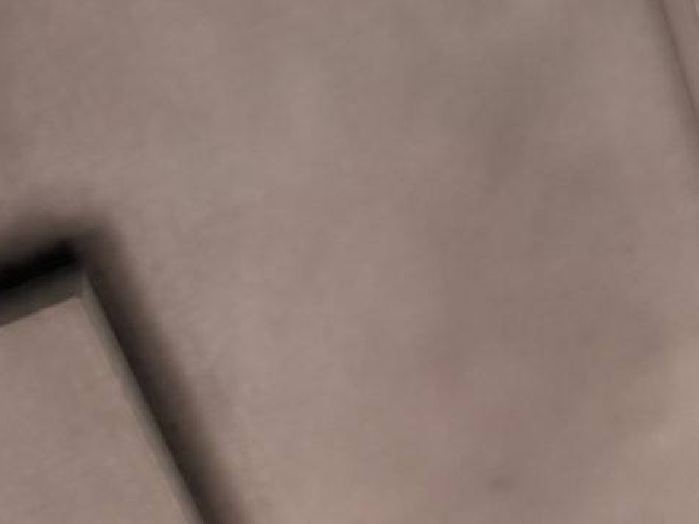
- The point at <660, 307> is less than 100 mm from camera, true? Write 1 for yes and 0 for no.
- 0
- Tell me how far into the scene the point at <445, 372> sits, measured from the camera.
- 197 mm
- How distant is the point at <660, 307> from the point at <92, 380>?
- 63 mm
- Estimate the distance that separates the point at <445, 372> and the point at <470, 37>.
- 38 mm
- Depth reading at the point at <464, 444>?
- 201 mm
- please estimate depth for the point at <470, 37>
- 182 mm
